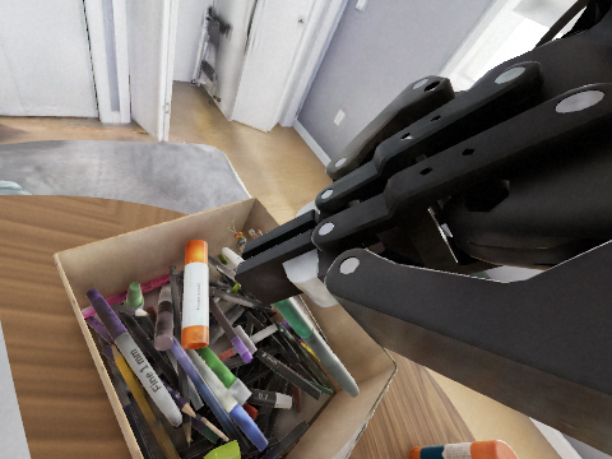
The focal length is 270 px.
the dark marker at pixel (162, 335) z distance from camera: 199 mm
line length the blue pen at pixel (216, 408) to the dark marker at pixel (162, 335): 77 mm
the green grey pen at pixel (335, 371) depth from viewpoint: 157 mm
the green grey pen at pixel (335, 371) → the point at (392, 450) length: 240 mm
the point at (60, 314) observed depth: 235 mm
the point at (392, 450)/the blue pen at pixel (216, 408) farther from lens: The point at (392, 450)
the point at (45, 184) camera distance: 786 mm
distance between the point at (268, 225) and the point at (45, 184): 959 mm
